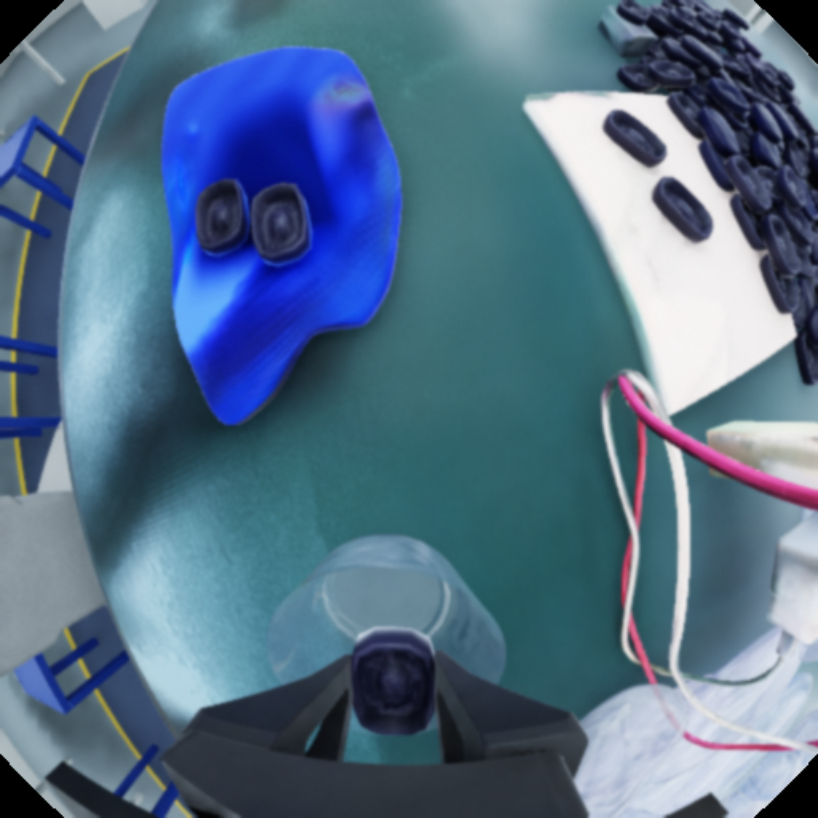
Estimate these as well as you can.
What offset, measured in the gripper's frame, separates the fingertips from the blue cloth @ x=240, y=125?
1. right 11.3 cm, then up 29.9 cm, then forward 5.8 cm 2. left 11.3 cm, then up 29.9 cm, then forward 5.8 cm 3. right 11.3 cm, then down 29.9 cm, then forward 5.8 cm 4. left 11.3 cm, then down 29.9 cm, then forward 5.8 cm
2. left 11.3 cm, then up 29.9 cm, then forward 5.8 cm
